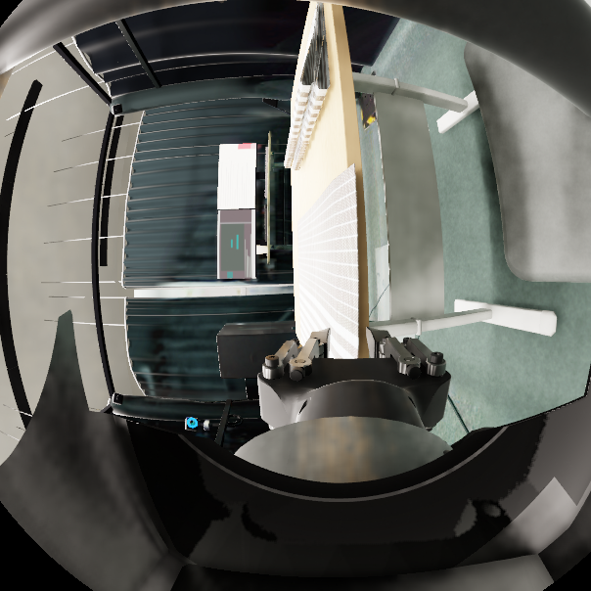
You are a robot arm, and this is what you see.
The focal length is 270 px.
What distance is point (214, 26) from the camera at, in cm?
99.7 cm

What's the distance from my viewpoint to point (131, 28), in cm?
84.1 cm

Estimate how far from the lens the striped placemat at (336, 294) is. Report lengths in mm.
285 mm

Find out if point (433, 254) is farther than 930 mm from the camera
no

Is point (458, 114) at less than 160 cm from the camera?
yes

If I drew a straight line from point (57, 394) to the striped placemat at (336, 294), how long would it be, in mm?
280 mm

